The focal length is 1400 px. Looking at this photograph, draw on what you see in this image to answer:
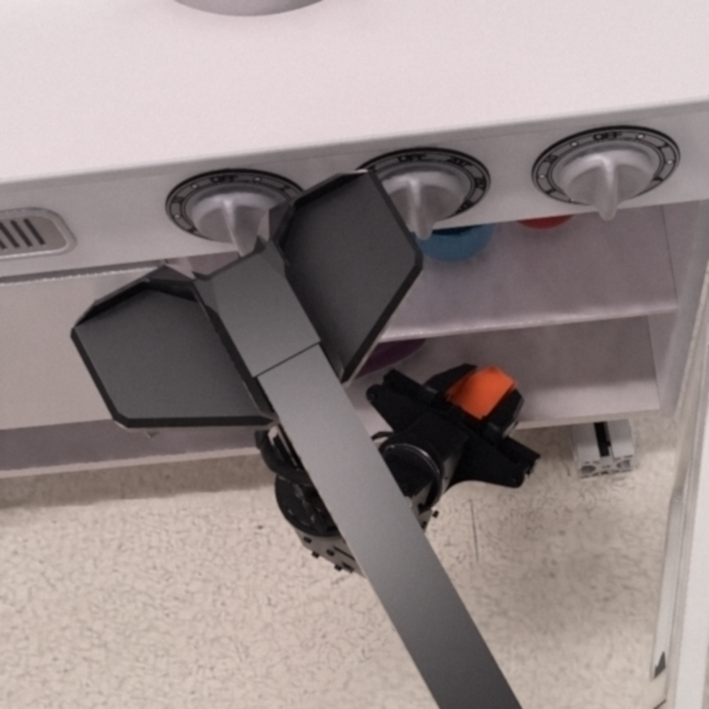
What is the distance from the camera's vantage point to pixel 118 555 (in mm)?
1001

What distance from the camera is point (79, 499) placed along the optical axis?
3.351 feet

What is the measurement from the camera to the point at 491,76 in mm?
535

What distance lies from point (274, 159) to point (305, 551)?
491mm

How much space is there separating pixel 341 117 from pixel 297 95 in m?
0.021

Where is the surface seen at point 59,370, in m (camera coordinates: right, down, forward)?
(-0.155, 0.009, 0.737)

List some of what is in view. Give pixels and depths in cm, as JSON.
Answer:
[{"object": "stove knob", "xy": [581, 175], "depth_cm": 56.2}]

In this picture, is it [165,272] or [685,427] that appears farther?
[685,427]

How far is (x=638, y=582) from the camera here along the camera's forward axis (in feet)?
3.096

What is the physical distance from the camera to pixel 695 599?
0.547 meters

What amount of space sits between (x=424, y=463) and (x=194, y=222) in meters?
0.219

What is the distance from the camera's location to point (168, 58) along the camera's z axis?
1.834ft

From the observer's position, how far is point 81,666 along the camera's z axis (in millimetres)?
973

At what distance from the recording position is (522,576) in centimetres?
95.6

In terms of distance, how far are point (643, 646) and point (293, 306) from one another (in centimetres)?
59.5

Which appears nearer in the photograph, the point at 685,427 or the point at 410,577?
the point at 410,577

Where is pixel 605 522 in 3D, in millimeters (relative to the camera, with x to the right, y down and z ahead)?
(172, 116, 963)

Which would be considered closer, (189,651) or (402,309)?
(402,309)
